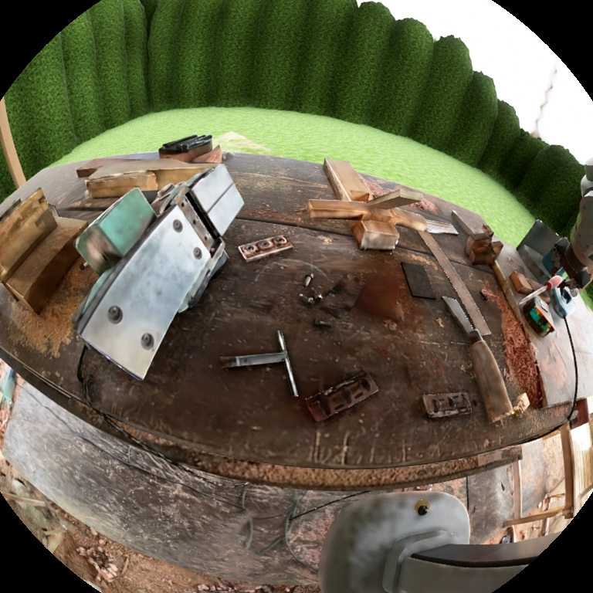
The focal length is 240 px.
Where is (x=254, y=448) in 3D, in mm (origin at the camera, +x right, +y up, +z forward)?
(-43, -154, 213)

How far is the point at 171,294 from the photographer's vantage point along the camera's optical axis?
0.766 ft

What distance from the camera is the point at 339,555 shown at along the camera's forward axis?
1.420 ft

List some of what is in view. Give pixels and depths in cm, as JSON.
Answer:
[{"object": "electric planer", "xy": [178, 229], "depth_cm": 24.8}, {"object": "ruler", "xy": [451, 276], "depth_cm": 42.4}, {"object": "wooden hand plane", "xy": [362, 204], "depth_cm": 41.5}, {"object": "black power cable", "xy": [122, 432], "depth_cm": 23.6}, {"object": "black rods", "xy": [186, 146], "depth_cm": 51.1}]

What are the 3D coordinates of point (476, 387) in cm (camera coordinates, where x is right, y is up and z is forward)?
(26.8, -13.6, 27.9)

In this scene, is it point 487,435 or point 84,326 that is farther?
point 487,435

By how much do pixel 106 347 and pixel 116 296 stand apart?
4.5 centimetres

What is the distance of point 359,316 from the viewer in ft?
1.10

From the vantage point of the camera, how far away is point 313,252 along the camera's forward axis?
1.341 ft

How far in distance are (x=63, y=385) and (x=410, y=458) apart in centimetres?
44.0

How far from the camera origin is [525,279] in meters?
0.41

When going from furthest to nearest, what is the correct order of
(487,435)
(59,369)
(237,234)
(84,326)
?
1. (237,234)
2. (487,435)
3. (59,369)
4. (84,326)

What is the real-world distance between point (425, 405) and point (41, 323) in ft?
1.91

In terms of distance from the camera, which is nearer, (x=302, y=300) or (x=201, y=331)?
(x=201, y=331)

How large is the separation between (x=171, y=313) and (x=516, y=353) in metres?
0.56

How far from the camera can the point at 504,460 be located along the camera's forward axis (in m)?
0.35

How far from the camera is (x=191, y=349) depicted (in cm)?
27.2

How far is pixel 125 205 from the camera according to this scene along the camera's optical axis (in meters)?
0.19
